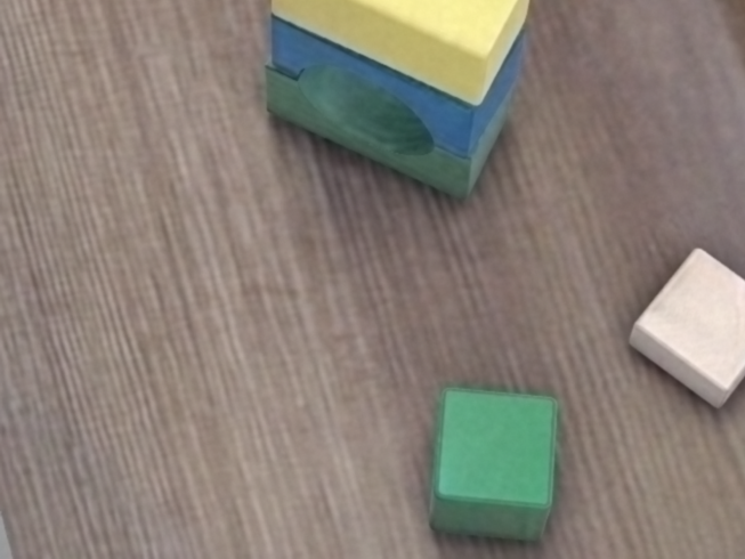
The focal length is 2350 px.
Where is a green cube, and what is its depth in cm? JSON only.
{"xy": [496, 447], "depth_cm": 59.1}
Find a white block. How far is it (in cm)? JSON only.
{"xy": [685, 330], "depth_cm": 62.2}
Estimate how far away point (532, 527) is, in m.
0.600
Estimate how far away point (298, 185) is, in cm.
65.2
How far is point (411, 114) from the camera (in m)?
0.649
